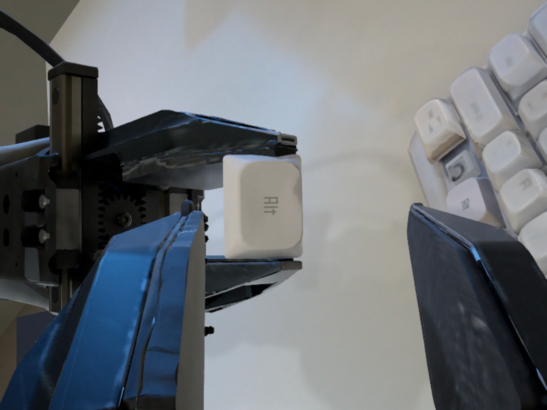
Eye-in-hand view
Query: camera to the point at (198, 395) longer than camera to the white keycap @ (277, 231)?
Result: No
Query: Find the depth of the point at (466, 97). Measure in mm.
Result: 235 millimeters
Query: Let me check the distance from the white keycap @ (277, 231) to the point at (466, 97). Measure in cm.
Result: 14 centimeters
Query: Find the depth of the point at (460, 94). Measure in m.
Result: 0.24 meters
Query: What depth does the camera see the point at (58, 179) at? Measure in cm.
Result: 18 centimeters
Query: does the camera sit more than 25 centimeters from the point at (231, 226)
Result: No
